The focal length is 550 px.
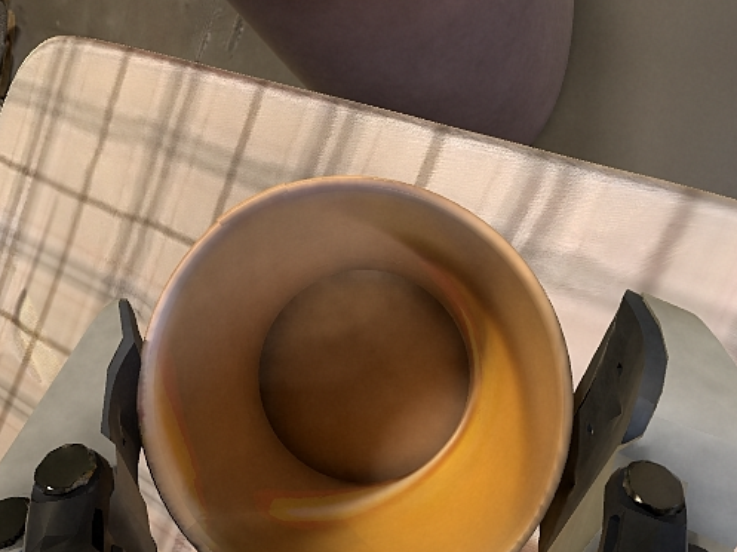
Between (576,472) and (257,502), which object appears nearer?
(576,472)

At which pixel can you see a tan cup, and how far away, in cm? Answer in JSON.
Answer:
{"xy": [375, 437], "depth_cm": 18.5}

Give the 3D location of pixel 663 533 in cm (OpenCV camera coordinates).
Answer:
(3.6, 3.1, 6.5)

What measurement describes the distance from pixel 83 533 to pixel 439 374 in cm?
13.4

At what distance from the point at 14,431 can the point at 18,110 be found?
21.7cm

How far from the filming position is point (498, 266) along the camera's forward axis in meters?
0.12

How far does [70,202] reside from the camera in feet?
1.17

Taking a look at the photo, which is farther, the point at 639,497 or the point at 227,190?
the point at 227,190

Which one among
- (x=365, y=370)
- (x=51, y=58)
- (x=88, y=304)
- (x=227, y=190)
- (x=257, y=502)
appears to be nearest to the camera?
(x=257, y=502)

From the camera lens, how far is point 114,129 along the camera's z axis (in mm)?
348

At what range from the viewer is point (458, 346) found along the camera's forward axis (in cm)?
18.9

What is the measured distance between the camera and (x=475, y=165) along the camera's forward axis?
25.9cm

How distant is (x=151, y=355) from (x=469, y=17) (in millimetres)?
445

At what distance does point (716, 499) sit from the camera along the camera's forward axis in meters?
0.08

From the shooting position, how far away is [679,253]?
0.22 metres

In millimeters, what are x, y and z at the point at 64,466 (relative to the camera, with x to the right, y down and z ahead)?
(-42, 27, 75)

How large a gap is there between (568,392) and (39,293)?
35.9cm

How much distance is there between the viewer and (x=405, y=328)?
0.623ft
